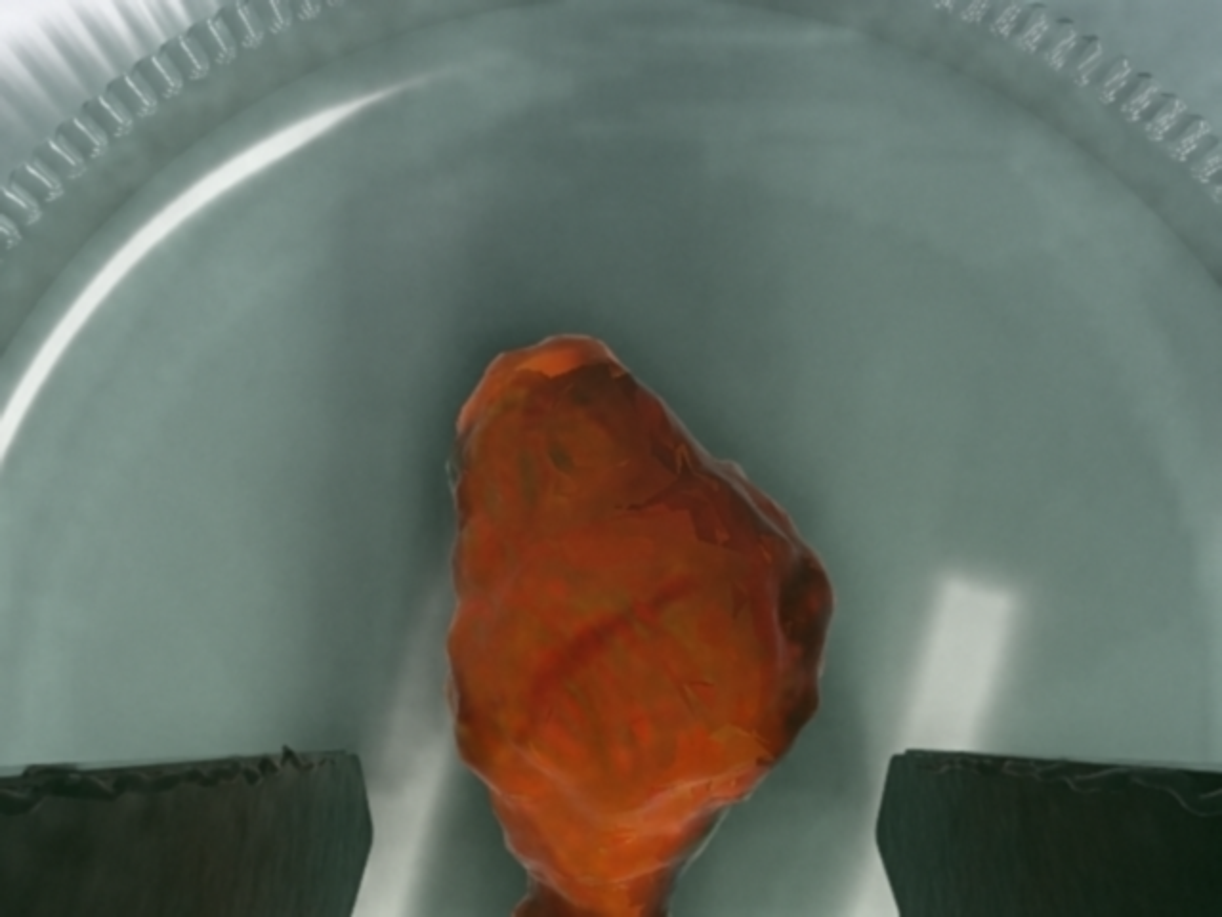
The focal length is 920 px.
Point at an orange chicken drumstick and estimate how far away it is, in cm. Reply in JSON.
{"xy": [606, 738], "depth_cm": 7.0}
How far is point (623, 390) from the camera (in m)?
0.080
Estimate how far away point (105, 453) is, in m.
0.101
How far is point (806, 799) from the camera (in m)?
0.102
